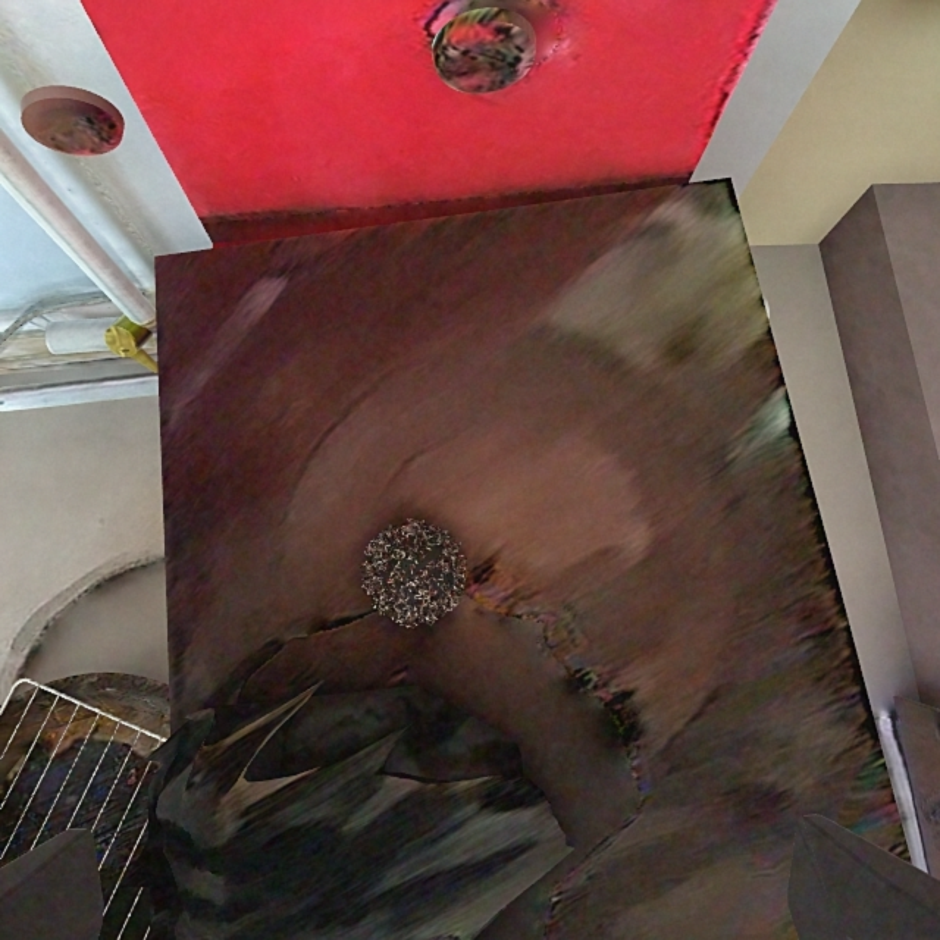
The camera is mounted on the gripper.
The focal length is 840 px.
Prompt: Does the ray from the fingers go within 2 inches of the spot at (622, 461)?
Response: no

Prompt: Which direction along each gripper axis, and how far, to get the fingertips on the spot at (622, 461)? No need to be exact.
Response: right by 4 inches, then down by 2 inches, then forward by 14 inches

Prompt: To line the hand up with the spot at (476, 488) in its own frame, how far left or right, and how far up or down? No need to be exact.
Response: right by 1 inch, down by 3 inches

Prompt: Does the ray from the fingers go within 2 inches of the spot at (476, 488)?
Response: no

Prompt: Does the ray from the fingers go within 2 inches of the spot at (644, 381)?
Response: no

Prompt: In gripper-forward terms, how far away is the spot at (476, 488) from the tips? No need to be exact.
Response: approximately 14 inches

